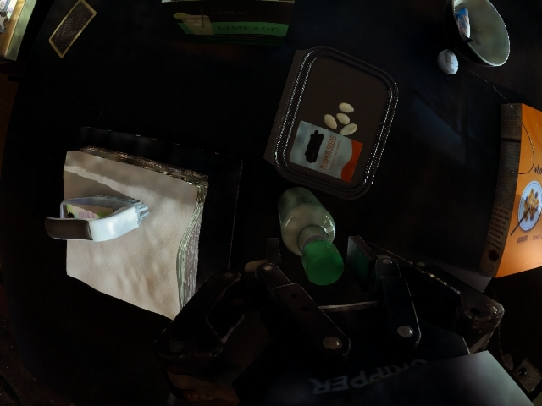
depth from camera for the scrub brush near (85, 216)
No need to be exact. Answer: 20 centimetres
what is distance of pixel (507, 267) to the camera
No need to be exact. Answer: 30 centimetres
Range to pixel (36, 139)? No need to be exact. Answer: 28 centimetres
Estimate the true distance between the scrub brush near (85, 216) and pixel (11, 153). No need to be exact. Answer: 32 centimetres
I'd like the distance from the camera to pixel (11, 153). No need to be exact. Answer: 28 centimetres
